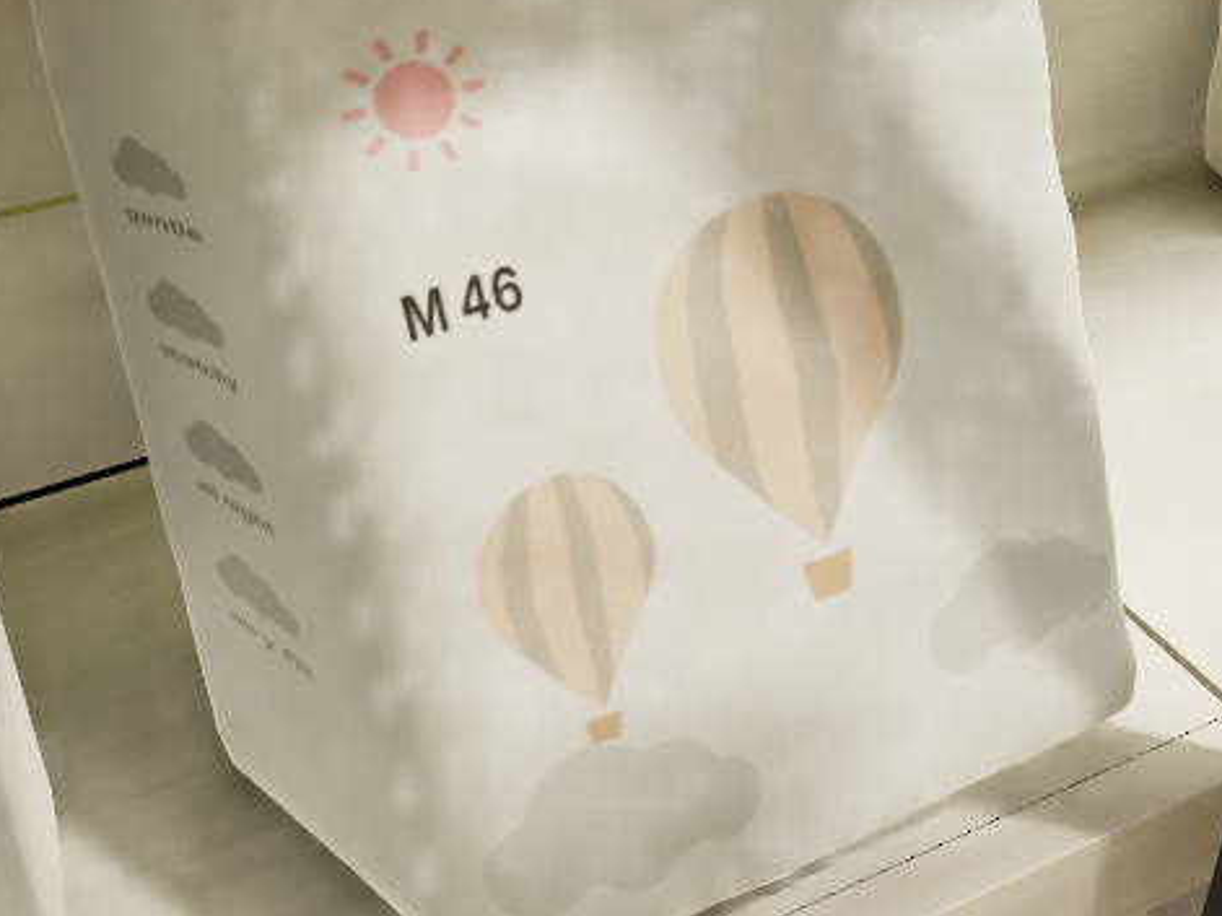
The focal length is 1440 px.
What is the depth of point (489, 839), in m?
0.335
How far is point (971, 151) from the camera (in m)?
0.367
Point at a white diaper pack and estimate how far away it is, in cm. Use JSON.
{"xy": [691, 260], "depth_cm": 34.2}
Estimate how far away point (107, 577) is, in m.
0.530
